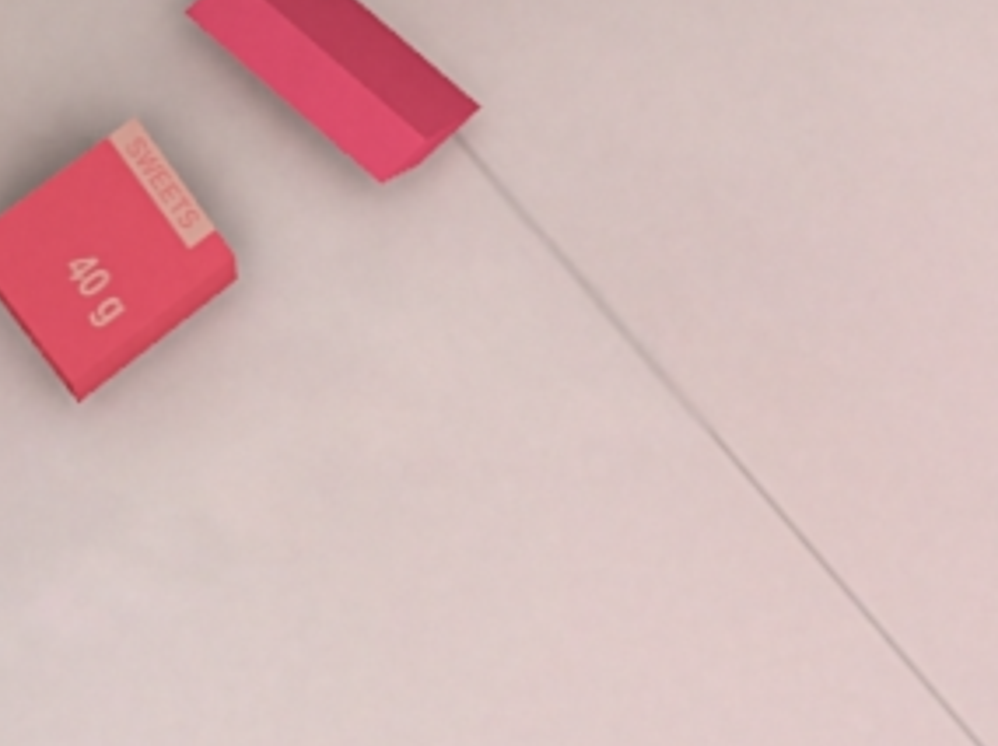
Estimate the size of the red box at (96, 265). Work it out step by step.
Physical span ≈ 6.4 cm
Opposite edges: (17, 325), (192, 194)
Apparent span = √((192 - 17)² + (325 - 194)²) = 219 px
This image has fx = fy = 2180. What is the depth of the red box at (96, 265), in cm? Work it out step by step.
Distance = focal length · physical span / apparent span = 2180 · 6.4 / 219 = 63.7 cm
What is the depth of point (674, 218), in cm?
70.7
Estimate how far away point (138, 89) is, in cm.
69.3
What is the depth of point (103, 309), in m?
0.642
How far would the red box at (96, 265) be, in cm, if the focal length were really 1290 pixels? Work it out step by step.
Distance = focal length · physical span / apparent span = 1290 · 6.4 / 219 = 37.7 cm
